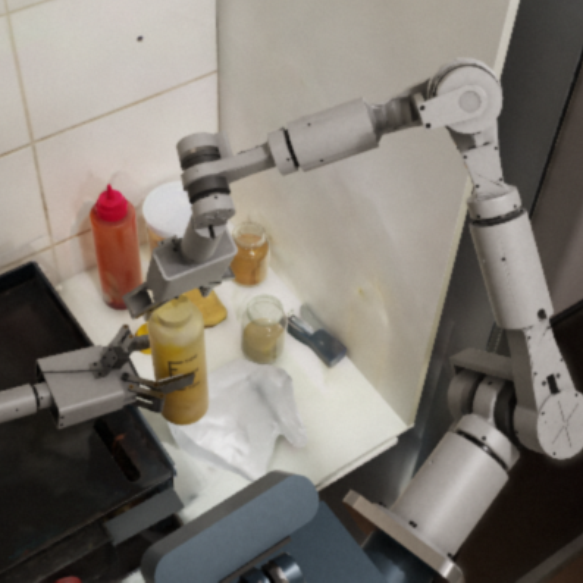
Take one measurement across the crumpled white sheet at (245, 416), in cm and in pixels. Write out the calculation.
Actual span: about 21.1 cm
Opposite edges: (191, 456), (292, 384)
Apparent span = sqrt((292 - 191)^2 + (456 - 384)^2) = 124 px
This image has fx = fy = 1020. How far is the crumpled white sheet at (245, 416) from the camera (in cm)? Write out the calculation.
Distance = focal length * actual span / apparent span = 1020 * 21.1 / 124 = 173.6 cm
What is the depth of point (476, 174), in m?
1.017
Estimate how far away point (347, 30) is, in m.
1.408
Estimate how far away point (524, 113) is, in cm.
124.6
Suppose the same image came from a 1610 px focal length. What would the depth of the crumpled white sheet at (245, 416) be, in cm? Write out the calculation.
Distance = focal length * actual span / apparent span = 1610 * 21.1 / 124 = 274.0 cm
